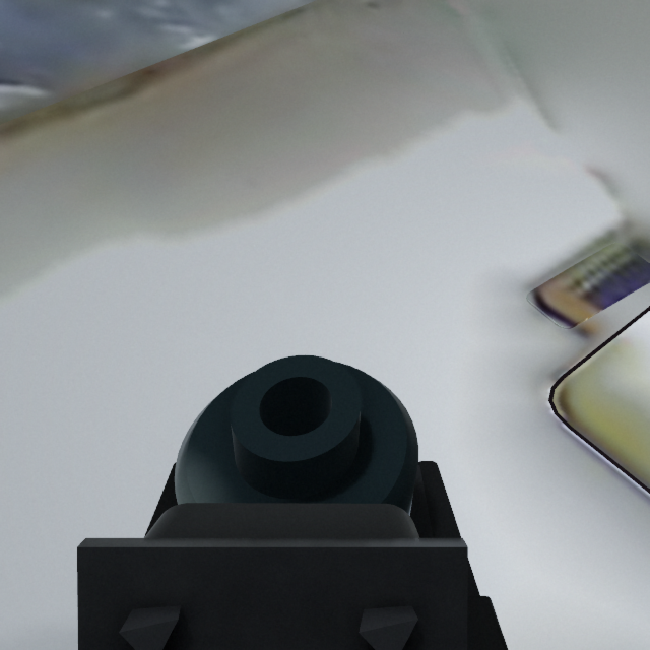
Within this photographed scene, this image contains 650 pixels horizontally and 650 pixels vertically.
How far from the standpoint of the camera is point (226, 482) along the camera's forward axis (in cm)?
11.2

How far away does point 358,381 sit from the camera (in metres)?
0.122

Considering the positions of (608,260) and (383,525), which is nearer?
(383,525)

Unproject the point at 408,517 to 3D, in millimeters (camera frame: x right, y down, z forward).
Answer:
(7, 17, 69)

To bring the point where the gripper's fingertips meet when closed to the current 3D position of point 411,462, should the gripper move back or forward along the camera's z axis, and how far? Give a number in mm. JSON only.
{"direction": "back", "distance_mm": 33}

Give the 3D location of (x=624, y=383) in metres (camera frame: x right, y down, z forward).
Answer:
(0.095, 0.019, 0.246)

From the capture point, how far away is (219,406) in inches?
4.75

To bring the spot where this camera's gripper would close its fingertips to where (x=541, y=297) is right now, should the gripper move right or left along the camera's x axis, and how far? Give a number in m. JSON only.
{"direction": "right", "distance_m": 0.080}

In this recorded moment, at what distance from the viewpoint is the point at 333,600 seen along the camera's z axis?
53 millimetres

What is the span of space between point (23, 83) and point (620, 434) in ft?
1.289

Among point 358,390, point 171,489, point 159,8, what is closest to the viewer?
point 358,390

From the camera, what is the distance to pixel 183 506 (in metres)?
0.069

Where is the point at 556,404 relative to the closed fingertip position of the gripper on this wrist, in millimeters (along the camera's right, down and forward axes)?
(76, -8, 93)

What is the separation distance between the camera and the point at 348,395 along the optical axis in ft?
0.359

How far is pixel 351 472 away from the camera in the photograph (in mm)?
111

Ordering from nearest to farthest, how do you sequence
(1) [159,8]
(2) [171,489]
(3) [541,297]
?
1. (2) [171,489]
2. (3) [541,297]
3. (1) [159,8]

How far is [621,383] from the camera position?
0.246 meters

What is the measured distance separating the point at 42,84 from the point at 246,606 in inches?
18.35

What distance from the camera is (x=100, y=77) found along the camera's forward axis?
472 mm

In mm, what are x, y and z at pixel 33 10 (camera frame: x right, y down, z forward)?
(-209, -226, 552)

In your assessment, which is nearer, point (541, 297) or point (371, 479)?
point (371, 479)

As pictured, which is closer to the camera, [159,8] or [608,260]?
[608,260]

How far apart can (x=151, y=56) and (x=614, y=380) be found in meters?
0.380

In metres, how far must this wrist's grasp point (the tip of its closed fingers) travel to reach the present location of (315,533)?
0.087

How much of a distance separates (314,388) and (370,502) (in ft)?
0.060

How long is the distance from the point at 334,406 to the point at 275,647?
5.6 cm
